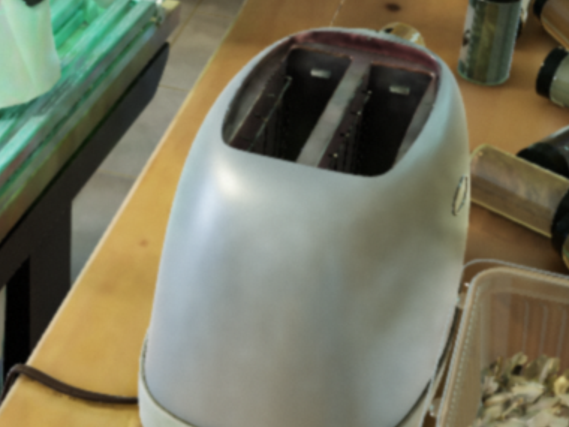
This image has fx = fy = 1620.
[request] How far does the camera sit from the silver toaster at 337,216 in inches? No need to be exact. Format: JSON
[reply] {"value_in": 33}
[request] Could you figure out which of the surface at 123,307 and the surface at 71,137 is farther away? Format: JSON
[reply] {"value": "surface at 71,137"}
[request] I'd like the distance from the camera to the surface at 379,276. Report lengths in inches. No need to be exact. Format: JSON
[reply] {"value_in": 34}
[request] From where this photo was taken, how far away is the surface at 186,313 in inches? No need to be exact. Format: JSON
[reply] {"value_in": 34}
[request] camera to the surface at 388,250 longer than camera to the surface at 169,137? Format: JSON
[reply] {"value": false}
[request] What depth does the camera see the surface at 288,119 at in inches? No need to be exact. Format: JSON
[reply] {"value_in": 39}
